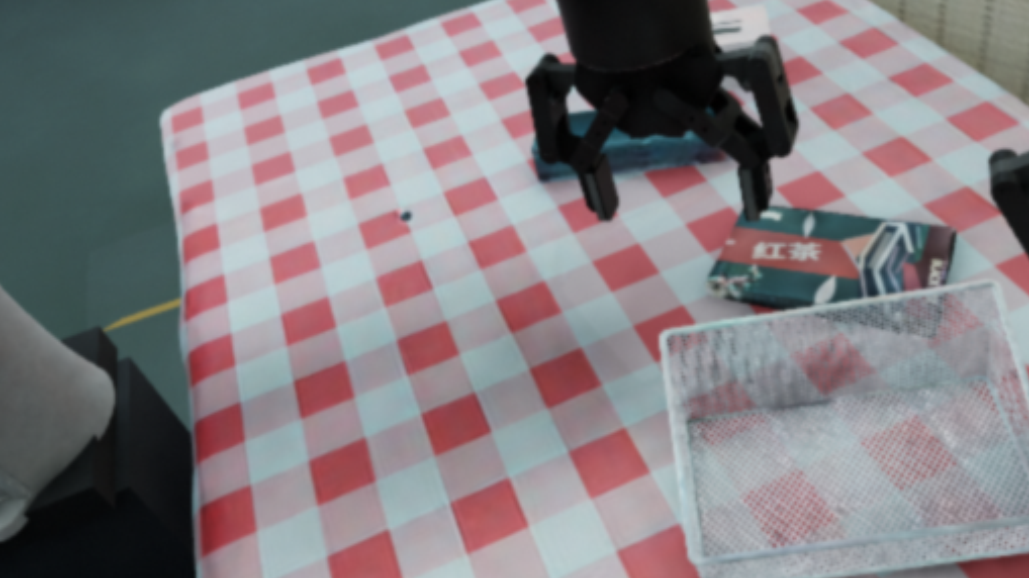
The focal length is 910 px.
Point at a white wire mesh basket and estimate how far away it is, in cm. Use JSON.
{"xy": [904, 536], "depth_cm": 46.7}
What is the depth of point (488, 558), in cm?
54.4
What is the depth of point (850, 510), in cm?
52.2
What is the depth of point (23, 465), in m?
0.601
